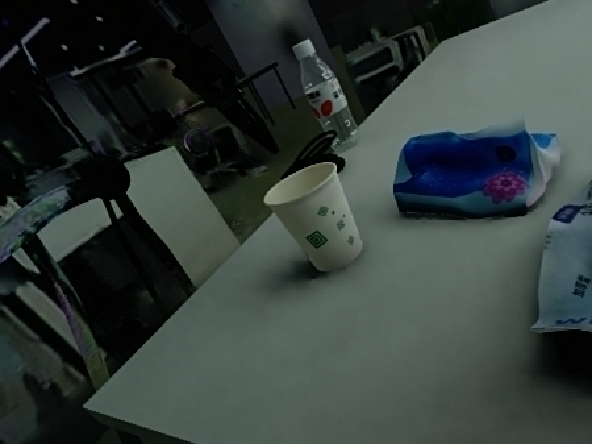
**Does the width of the white paper cup seen at (325, 239) exceed 2.6 cm?**
Yes

**Which of the coiled cable seen at (332, 157) or the white paper cup seen at (325, 239) is the shorter distance from the camera?**
white paper cup

**What is the longest measurement of the white paper cup seen at (325, 239) in cm? Number only.**
10.4

**How long is the blue tissue pack seen at (446, 162) in actual size in cm? Number only.**
15.6

**How far would I have to move to get from the clear plastic bottle seen at (322, 98) to the blue tissue pack seen at (446, 162) in a straight line in cm? Number only.**
32.5

